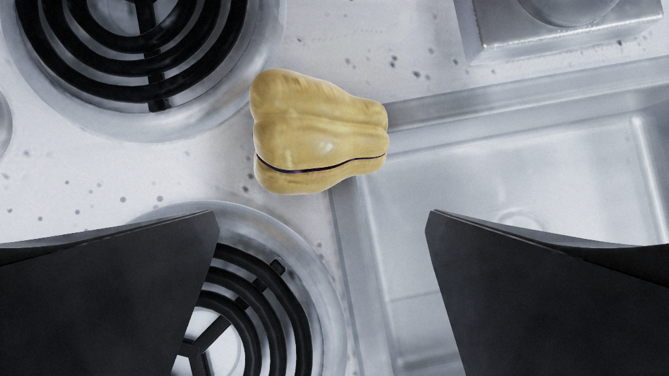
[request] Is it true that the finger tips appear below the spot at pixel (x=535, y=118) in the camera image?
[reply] Yes.
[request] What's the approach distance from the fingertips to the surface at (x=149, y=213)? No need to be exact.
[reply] Around 3 centimetres to go.
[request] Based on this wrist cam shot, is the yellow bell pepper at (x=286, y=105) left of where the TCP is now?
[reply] yes
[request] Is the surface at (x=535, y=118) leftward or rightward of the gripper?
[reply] Right, that's it.
